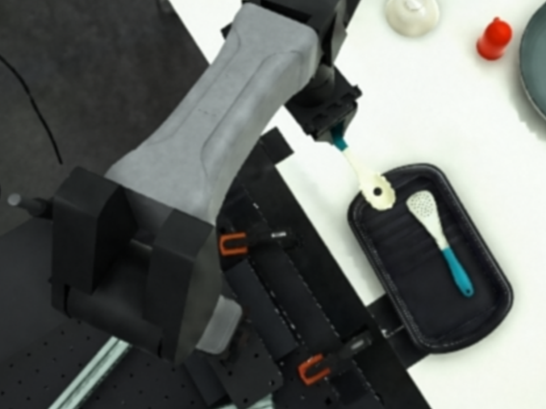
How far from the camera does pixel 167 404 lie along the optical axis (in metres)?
0.772

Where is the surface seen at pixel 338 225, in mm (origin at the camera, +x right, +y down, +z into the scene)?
(95, 30, 765)

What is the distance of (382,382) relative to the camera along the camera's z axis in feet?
4.797

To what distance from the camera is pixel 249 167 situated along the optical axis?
1.606 metres

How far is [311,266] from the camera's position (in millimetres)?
1537

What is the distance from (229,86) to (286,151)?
42.4 cm

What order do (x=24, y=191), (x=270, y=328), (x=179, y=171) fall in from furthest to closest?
(x=24, y=191) → (x=270, y=328) → (x=179, y=171)

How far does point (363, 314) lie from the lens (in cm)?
149.6

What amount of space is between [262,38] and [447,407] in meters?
0.558

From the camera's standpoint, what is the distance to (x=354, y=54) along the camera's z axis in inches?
31.60

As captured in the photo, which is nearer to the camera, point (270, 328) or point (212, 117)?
point (212, 117)

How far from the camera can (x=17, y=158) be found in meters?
1.703

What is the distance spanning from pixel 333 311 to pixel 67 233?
4.066ft

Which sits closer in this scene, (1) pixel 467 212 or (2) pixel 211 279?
(2) pixel 211 279

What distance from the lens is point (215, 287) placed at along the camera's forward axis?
38.4cm

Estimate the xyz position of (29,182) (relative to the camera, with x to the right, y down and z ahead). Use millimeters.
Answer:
(-694, -69, 1686)

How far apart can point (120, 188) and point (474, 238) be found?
526 millimetres
